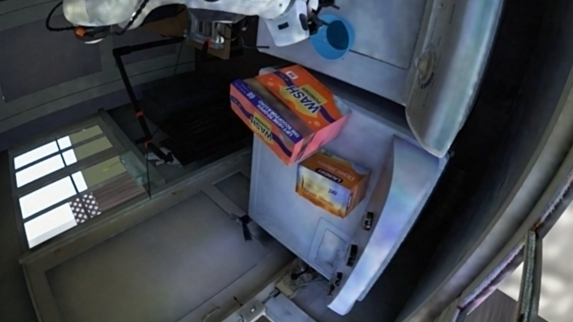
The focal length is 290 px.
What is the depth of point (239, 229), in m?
1.517
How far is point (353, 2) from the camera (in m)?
0.637
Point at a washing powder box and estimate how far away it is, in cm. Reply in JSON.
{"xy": [270, 114], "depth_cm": 64.6}
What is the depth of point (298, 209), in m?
1.091
